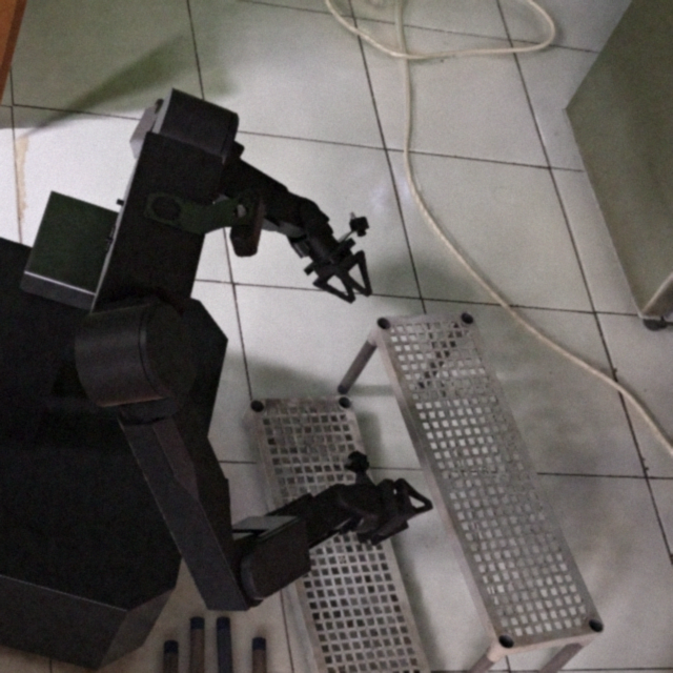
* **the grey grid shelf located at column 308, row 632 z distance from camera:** 8.7 feet
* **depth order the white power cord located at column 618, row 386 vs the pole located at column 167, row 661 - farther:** The white power cord
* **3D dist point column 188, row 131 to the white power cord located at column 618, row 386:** 4.4 feet
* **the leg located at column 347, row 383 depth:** 9.8 feet
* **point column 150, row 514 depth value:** 8.0 feet
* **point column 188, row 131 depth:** 7.3 feet
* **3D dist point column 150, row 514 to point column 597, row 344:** 4.1 feet
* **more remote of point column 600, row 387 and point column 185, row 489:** Point column 600, row 387
